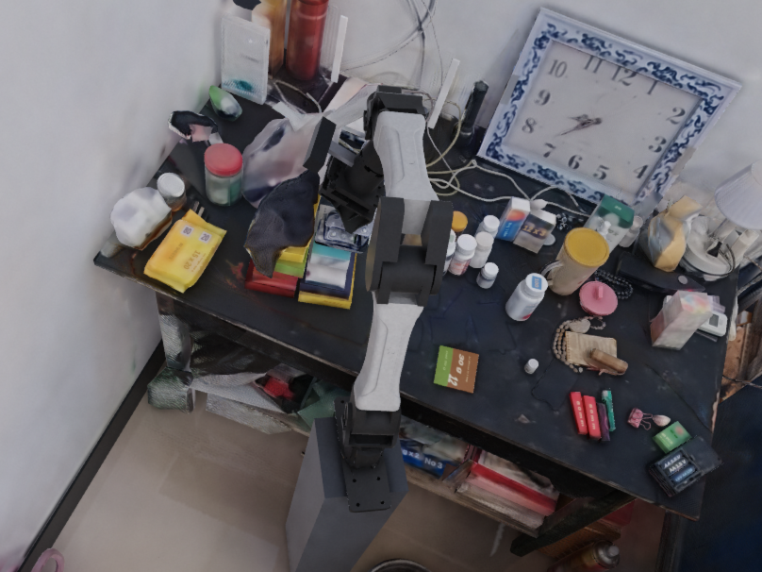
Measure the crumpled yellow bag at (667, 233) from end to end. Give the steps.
Physical span: about 14.5 cm
Edge pixels: (655, 266), (683, 195)
Span in the image = sqrt((683 - 655)^2 + (266 - 195)^2) = 76 px
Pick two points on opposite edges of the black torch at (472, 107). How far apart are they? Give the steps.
Physical span: about 14.7 cm
Edge pixels: (460, 147), (481, 80)
Span in the image = sqrt((481 - 460)^2 + (147 - 80)^2) = 70 px
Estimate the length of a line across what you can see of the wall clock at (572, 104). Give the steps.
Physical span: about 38.0 cm
Edge pixels: (508, 78), (693, 153)
Span in the image = sqrt((693 - 508)^2 + (153 - 78)^2) = 200 px
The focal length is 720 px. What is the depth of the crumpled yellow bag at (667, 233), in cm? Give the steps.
Depth = focal length * physical span / span in the image = 720 * 14.5 / 76 = 137.4 cm
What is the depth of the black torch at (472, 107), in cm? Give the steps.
Depth = focal length * physical span / span in the image = 720 * 14.7 / 70 = 151.2 cm
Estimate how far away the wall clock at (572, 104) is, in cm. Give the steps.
Depth = focal length * physical span / span in the image = 720 * 38.0 / 200 = 136.8 cm
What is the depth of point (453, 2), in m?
1.373
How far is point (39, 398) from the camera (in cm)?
135.9
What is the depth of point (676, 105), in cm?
134.5
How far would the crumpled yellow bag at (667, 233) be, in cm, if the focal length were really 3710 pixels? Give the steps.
Depth = focal length * physical span / span in the image = 3710 * 14.5 / 76 = 707.8 cm
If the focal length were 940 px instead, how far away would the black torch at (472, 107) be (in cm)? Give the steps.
Depth = focal length * physical span / span in the image = 940 * 14.7 / 70 = 197.4 cm
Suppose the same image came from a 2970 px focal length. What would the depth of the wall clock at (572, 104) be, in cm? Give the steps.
Depth = focal length * physical span / span in the image = 2970 * 38.0 / 200 = 564.3 cm
